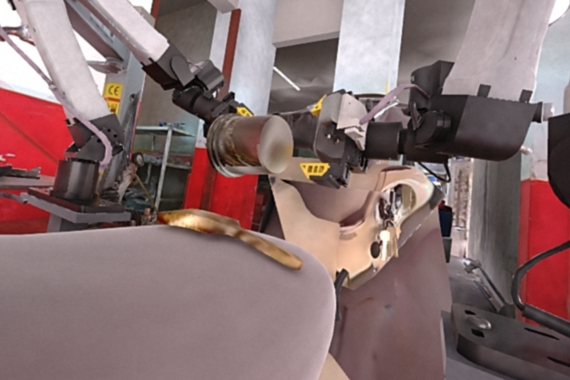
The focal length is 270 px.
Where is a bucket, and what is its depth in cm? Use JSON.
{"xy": [259, 149], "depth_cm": 43.6}
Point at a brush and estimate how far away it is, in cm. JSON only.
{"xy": [222, 223], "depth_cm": 28.7}
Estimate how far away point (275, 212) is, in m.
0.751
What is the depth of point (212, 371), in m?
0.119
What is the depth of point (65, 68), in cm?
42.5
